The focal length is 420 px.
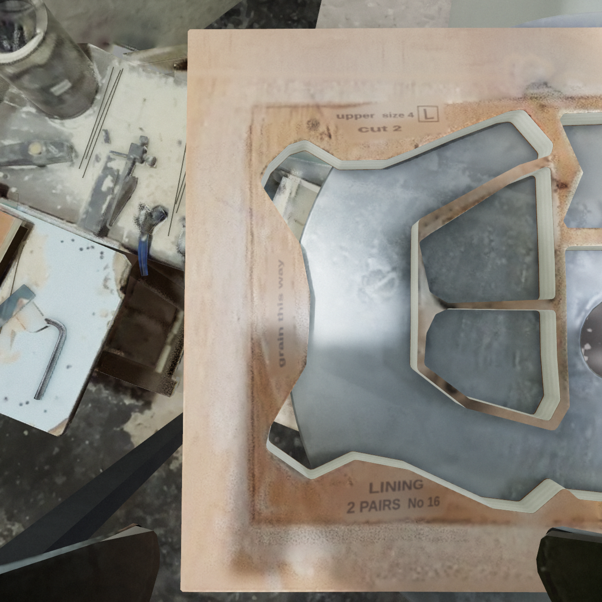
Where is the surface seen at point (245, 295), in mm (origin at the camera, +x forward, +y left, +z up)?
(191, 25, 3)

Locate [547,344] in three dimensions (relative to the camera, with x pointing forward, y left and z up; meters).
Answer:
(0.196, -0.116, -0.020)

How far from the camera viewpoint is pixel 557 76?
19.5cm

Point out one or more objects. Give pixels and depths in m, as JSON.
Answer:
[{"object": "hex key", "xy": [42, 390], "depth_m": 0.563}, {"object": "flat steel bar", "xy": [100, 208], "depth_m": 0.629}, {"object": "wooden frame panel", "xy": [265, 503], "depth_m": 0.186}]

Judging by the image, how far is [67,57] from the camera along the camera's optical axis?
0.562m

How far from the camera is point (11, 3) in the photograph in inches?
20.95

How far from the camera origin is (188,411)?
0.618ft

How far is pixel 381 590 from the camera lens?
0.604 ft

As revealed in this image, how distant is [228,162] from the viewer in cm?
19.4

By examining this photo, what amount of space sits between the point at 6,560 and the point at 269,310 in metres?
0.441

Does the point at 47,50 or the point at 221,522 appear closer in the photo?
the point at 221,522

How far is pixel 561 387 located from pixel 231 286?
156 mm

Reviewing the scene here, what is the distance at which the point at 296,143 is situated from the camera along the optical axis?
0.196 meters

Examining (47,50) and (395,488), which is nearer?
(395,488)

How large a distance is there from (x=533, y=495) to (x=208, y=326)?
170mm

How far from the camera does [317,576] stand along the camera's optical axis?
0.184 metres
